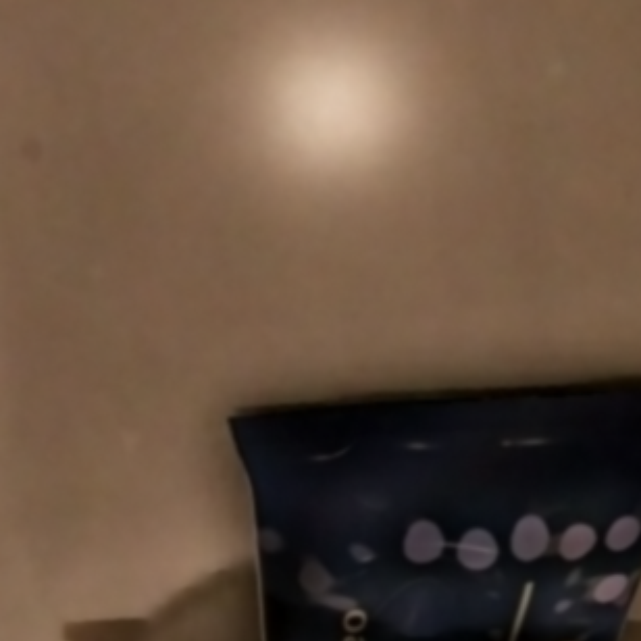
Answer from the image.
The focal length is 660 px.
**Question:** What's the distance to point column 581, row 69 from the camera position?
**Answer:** 80 mm

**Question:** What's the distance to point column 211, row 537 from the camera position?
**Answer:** 97 mm

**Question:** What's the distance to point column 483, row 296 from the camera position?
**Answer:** 87 mm

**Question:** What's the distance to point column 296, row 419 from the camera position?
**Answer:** 87 mm

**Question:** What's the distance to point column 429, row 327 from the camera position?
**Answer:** 89 mm

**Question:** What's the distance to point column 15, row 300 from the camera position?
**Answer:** 88 mm

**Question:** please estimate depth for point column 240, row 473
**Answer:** 94 mm

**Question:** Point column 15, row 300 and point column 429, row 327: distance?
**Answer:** 59 mm

